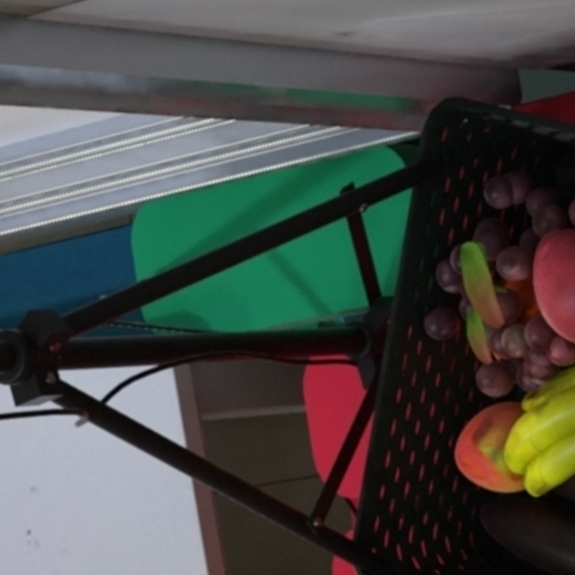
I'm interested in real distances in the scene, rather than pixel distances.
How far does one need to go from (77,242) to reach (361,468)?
465 mm

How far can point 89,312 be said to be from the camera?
6.608 ft

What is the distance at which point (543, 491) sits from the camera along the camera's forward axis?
2.186 m

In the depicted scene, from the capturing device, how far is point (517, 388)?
2.295 meters

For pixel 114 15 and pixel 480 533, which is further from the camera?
pixel 480 533

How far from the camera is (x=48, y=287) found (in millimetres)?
2745

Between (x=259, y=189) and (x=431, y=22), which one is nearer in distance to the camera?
(x=431, y=22)

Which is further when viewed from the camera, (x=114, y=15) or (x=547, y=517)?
(x=547, y=517)

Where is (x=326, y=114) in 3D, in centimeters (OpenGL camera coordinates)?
(2.9, 12.8, -216.7)

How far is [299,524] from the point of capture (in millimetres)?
2188

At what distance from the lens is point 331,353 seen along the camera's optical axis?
7.576ft

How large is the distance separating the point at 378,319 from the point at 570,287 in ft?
0.926

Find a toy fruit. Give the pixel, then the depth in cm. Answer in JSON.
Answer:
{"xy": [548, 434], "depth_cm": 215.2}

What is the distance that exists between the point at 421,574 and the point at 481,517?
2.51 inches

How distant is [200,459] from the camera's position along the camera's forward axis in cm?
211.1

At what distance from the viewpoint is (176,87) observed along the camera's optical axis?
196.5 cm

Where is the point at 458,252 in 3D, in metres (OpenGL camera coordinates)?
(0.128, 0.026, -2.205)

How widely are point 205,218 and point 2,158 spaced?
0.197m
